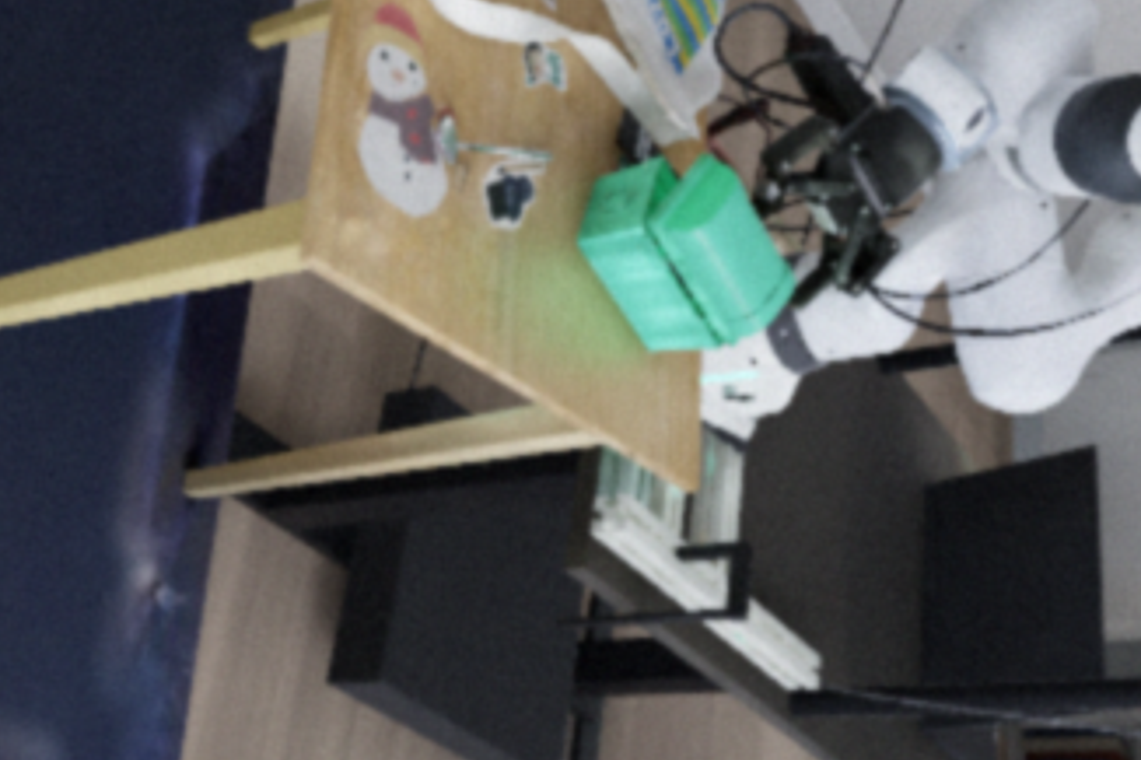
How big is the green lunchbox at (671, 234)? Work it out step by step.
Actual size ≈ 15.5 cm
Opposite edges: (633, 168), (734, 345)
Size in pixels = √((734 − 633)² + (345 − 168)²) = 204 px
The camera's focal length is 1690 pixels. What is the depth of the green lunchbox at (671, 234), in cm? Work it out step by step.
Depth = focal length × actual size ÷ size in pixels = 1690 × 15.5 ÷ 204 = 128.4 cm
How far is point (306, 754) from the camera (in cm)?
234.0
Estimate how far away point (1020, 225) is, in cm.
155.9
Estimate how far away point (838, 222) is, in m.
1.323
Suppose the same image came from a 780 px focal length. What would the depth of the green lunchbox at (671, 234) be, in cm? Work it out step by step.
Depth = focal length × actual size ÷ size in pixels = 780 × 15.5 ÷ 204 = 59.3 cm
